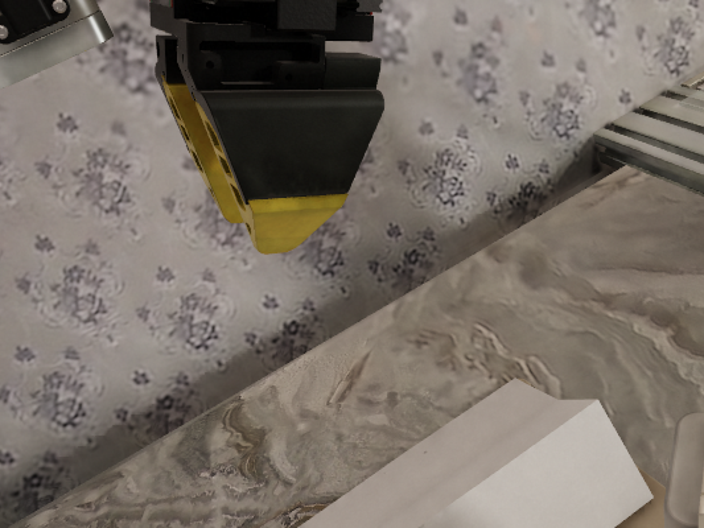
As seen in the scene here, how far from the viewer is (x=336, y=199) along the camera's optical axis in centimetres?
26.4

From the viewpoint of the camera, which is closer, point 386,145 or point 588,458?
point 588,458

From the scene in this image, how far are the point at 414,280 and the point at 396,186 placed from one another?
0.086 m

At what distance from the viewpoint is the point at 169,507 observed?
48.7 cm

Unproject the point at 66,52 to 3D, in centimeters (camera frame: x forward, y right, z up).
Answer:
(24.8, -9.1, 6.7)

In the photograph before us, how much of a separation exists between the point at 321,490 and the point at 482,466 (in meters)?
0.119

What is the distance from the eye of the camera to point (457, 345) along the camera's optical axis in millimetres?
504

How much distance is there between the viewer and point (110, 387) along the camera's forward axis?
0.602 meters

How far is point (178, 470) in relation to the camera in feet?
1.684

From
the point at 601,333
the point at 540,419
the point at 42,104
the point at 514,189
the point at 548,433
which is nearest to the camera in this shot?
the point at 548,433

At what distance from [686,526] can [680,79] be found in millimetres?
559

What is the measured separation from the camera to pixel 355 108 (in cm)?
25.4

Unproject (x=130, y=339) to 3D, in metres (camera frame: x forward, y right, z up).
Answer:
(0.593, -0.169, -0.058)

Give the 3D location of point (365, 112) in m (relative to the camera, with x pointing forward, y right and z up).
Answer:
(0.256, 0.004, 0.050)

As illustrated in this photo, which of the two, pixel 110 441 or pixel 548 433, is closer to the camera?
pixel 548 433

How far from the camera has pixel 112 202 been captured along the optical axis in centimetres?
55.2

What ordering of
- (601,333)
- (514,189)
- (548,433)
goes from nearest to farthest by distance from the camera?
1. (548,433)
2. (601,333)
3. (514,189)

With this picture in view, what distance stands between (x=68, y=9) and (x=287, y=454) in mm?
322

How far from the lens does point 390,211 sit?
2.062 feet

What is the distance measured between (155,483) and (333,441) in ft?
0.421

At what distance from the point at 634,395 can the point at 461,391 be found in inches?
3.98

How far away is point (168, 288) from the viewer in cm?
58.9
